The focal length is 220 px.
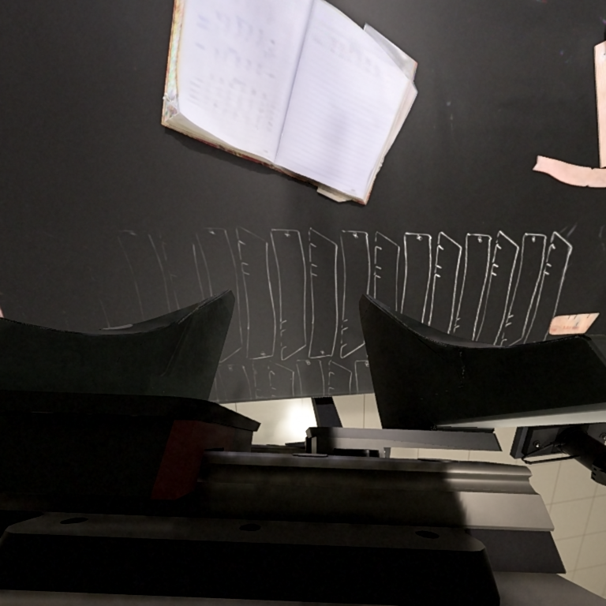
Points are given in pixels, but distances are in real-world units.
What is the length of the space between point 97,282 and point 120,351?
0.40 meters

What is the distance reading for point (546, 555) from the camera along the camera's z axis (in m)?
0.03

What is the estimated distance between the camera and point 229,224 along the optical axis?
0.34 m

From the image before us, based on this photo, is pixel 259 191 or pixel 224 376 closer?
pixel 259 191

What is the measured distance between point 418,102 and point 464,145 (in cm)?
10.2

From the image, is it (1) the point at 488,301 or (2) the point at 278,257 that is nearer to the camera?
(2) the point at 278,257

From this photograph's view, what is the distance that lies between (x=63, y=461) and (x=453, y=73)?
0.54 metres

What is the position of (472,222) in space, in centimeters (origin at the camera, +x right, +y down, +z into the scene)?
(29.9, -14.3, 38.5)

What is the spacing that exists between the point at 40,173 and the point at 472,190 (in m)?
0.66

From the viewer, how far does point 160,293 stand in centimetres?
36.0

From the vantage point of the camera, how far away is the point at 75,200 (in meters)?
0.32

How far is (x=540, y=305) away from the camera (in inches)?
17.39

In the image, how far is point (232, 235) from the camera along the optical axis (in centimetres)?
35.0

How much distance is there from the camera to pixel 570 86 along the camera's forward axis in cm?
34.7

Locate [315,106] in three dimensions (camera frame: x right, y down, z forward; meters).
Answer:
(0.017, -0.279, 0.308)

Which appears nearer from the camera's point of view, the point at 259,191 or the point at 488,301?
the point at 259,191

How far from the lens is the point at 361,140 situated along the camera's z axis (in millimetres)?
325

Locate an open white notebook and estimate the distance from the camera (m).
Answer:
[320, 85], 0.303 m
